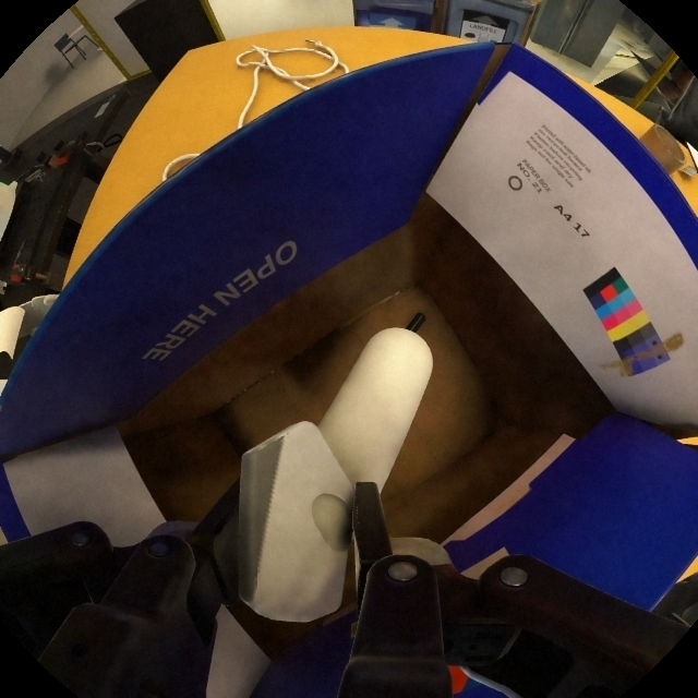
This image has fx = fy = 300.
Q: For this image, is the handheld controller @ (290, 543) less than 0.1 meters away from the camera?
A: yep
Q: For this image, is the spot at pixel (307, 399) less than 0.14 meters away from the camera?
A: nope
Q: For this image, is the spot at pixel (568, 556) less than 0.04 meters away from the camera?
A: nope
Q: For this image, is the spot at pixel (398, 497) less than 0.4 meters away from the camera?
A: yep
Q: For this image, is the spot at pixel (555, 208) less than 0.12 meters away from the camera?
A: yep
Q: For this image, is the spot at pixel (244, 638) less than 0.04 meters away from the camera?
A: nope
